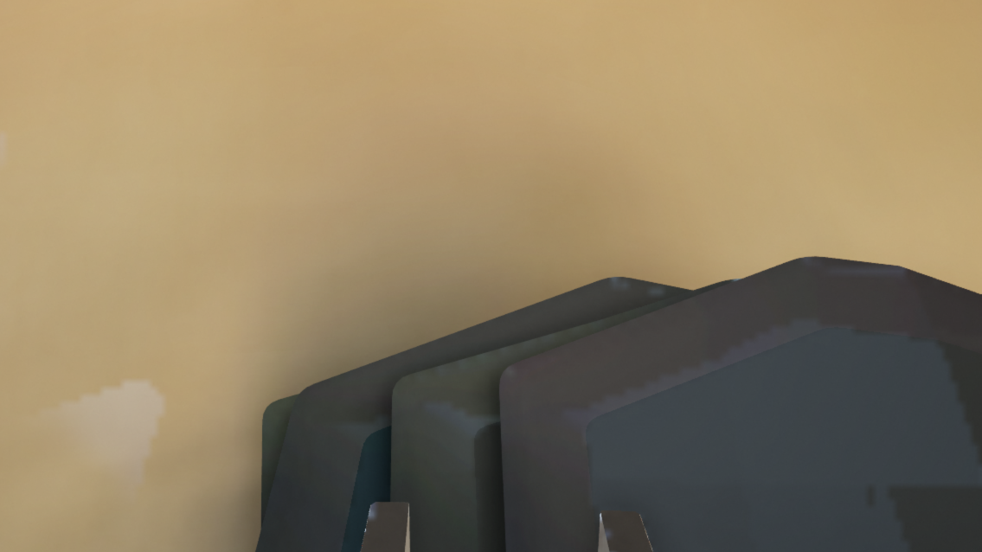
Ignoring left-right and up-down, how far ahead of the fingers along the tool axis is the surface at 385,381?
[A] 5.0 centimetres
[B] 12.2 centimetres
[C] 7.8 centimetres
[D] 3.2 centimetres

[C] 7.8 centimetres

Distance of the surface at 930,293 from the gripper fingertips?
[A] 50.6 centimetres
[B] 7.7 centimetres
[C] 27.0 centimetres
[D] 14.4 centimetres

[D] 14.4 centimetres

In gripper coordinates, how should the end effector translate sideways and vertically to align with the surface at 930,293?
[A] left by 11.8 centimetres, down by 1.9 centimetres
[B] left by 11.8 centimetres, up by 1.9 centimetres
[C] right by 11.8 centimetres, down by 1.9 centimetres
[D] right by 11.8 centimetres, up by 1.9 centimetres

[D] right by 11.8 centimetres, up by 1.9 centimetres

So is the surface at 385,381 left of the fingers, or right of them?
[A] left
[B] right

[A] left

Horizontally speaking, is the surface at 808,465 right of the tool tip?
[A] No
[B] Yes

[B] Yes

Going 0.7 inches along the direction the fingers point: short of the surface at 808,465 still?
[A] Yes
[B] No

[A] Yes

